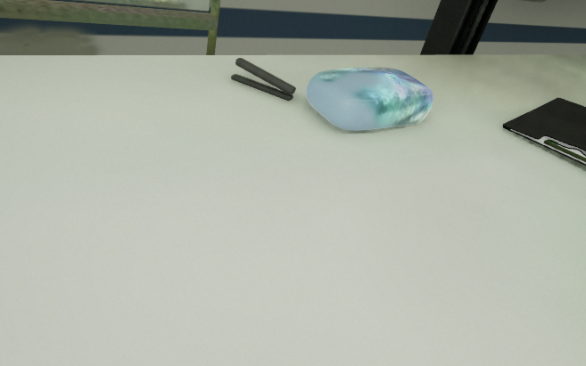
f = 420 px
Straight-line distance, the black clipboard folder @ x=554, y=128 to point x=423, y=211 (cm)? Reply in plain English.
Somewhere around 44.3 cm.
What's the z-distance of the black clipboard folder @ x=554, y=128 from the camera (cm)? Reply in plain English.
75.8 cm or so.
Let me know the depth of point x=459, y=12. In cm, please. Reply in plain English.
Roughly 112.1 cm from the viewpoint.
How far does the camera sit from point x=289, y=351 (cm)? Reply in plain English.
31.4 cm.
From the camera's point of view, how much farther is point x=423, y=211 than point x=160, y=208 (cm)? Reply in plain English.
8.6 cm.
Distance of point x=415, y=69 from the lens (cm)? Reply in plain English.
Around 91.9 cm.
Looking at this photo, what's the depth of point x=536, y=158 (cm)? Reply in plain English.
67.2 cm or so.
